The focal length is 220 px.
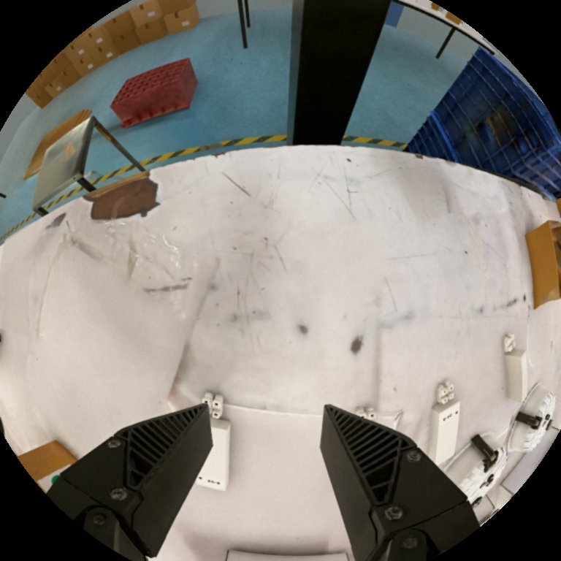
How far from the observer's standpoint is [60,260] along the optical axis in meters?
0.205

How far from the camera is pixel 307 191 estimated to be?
0.696 ft

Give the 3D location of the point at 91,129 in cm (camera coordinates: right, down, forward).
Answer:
(-63.2, -50.5, 40.7)

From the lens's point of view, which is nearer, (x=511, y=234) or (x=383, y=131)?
(x=511, y=234)

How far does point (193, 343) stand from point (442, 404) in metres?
0.291

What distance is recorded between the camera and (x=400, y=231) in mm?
208

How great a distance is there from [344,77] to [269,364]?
1.778ft

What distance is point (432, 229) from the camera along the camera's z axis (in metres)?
0.209

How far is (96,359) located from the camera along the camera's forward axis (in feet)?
0.626

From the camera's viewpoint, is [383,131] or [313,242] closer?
[313,242]

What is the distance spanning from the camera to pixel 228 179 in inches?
8.42

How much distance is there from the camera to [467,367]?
190mm

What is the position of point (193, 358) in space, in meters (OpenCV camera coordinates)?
(-0.085, 0.076, 0.193)

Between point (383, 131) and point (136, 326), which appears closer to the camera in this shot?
point (136, 326)

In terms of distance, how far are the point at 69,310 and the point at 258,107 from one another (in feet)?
5.374

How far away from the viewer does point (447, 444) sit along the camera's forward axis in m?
0.161

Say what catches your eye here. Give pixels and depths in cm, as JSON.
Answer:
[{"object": "led driver", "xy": [446, 431], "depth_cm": 16.3}, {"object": "metal stool", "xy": [67, 155], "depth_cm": 38.2}]

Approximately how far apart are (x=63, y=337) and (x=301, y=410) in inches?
12.97
